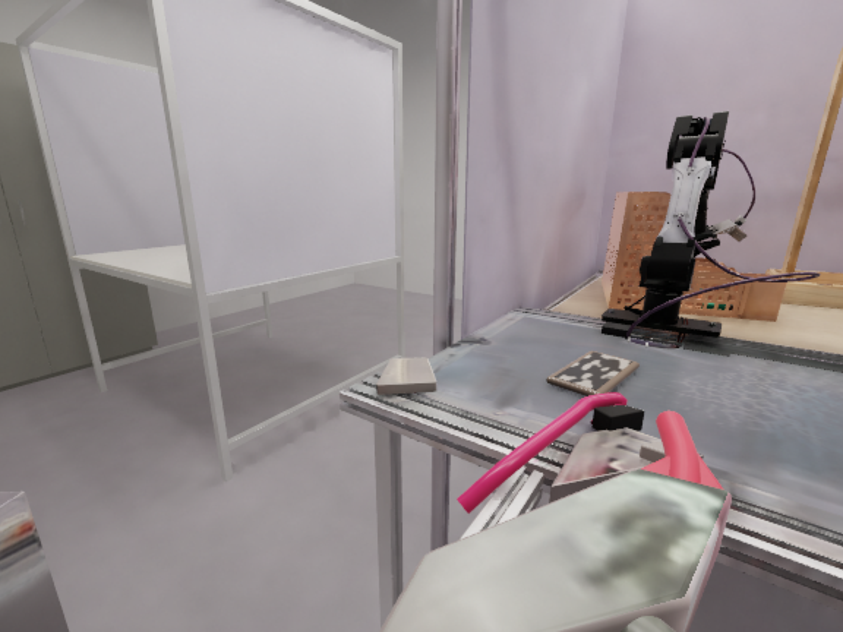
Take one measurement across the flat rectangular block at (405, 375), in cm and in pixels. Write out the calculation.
Physical size ≈ 7.7 cm
Opposite edges: (380, 377), (433, 374)
Size in the image = √((433 - 380)² + (377 - 374)²) = 53 px
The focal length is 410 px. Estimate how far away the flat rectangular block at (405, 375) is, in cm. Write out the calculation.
Depth = focal length × physical size / size in the image = 410 × 7.7 / 53 = 59.6 cm
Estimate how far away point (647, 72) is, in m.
1.374
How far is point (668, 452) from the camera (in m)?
0.280
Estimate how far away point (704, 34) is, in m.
1.269
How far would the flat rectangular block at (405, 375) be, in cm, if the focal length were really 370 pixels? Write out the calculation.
Depth = focal length × physical size / size in the image = 370 × 7.7 / 53 = 53.8 cm
